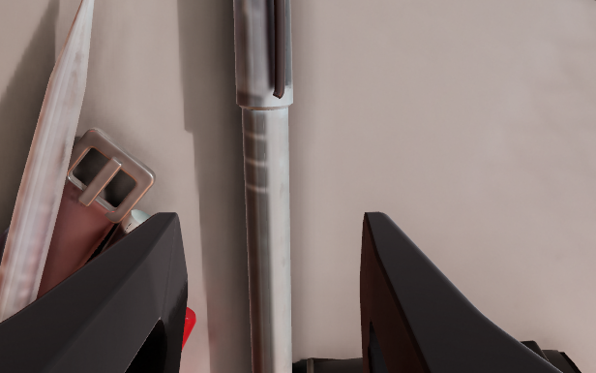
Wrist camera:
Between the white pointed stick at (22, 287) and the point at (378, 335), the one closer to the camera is the point at (378, 335).
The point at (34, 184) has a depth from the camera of thirteen centimetres.
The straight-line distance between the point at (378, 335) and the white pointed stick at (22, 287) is nine centimetres.
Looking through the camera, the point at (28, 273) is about thirteen centimetres away.
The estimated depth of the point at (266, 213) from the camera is thirteen centimetres.
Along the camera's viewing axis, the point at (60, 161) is thirteen centimetres out.
